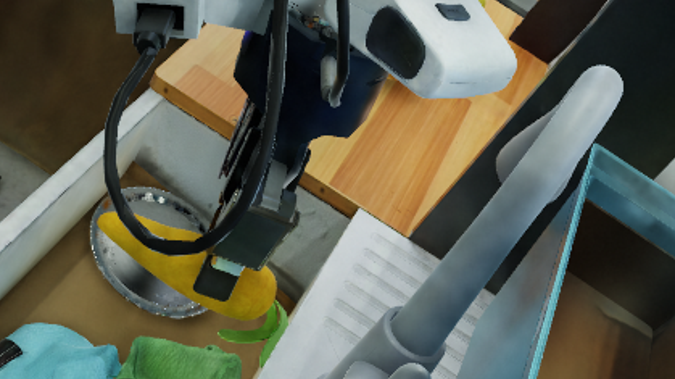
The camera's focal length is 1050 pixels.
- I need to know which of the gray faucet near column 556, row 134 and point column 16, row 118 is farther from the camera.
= point column 16, row 118
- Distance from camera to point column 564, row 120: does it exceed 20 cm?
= yes
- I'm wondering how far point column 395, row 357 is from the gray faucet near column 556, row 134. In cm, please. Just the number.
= 13.2
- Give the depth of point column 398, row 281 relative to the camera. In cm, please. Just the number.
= 64.8
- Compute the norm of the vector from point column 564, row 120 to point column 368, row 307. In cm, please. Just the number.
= 21.8
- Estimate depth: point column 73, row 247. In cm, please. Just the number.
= 65.4
